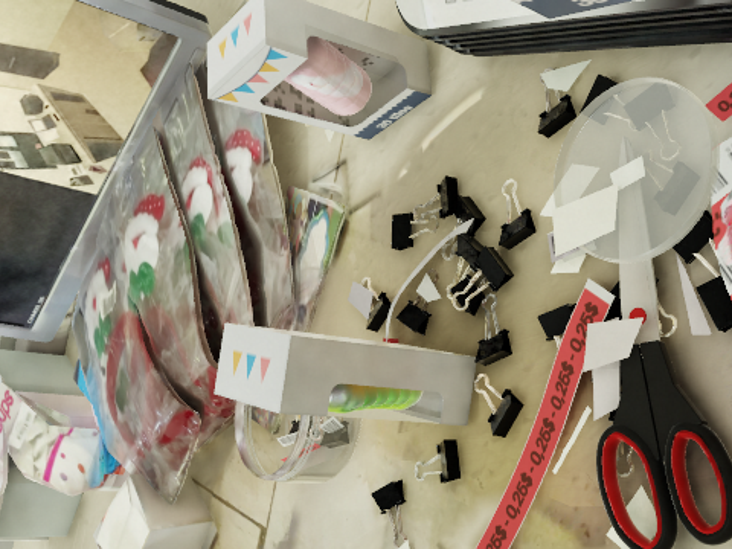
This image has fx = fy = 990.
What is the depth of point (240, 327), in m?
0.593
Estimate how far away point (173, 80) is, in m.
0.909
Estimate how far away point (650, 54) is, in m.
0.565
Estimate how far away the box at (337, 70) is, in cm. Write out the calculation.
True span ≈ 15.6 cm
Opposite edges: (212, 38), (431, 94)
Apparent span = √((431 − 212)² + (94 − 38)²) = 226 px
Distance = focal length × true span ÷ apparent span = 990 × 15.6 ÷ 226 = 68.3 cm
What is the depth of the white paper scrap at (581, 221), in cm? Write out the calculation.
True span ≈ 3.9 cm
Opposite edges: (553, 233), (615, 207)
Apparent span = √((615 − 553)² + (233 − 207)²) = 67 px
Distance = focal length × true span ÷ apparent span = 990 × 3.9 ÷ 67 = 57.6 cm
